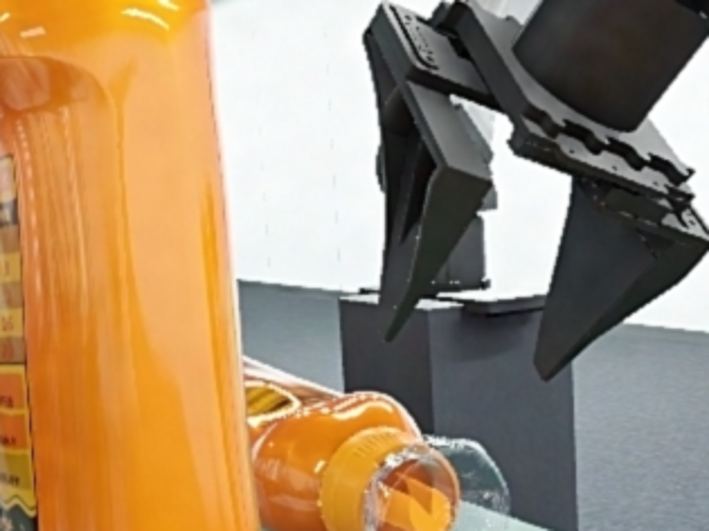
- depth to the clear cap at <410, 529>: 44 cm
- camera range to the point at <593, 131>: 40 cm
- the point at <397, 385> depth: 92 cm
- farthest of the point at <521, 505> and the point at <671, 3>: the point at <521, 505>
